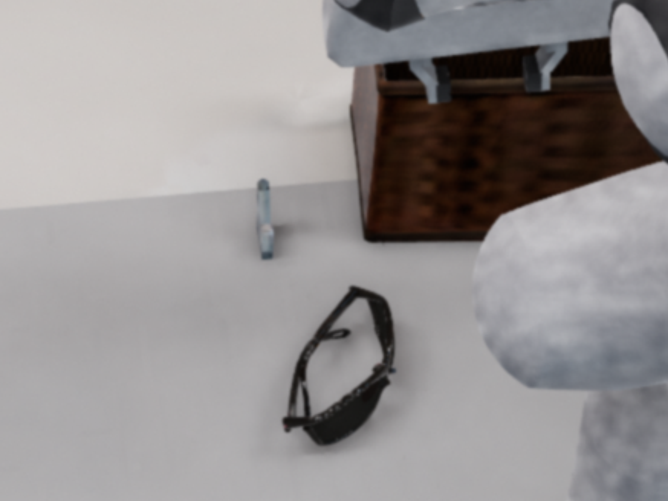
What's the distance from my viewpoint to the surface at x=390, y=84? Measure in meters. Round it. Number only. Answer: 1.8
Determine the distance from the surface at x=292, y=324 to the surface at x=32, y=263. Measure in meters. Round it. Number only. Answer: 0.2
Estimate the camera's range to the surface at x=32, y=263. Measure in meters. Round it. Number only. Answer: 1.9
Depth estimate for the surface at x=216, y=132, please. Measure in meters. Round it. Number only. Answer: 2.0
